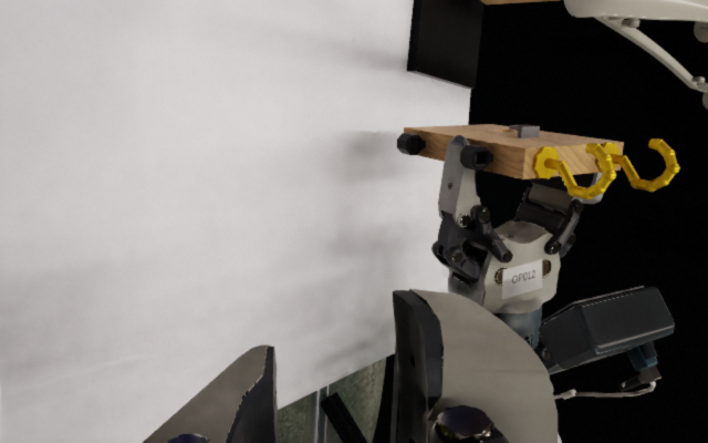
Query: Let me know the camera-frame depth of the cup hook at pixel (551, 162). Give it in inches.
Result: Its depth is about 14.6 in.
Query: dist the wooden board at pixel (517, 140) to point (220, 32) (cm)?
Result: That's roughly 19.3 cm.
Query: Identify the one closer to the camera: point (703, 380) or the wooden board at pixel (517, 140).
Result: the wooden board at pixel (517, 140)
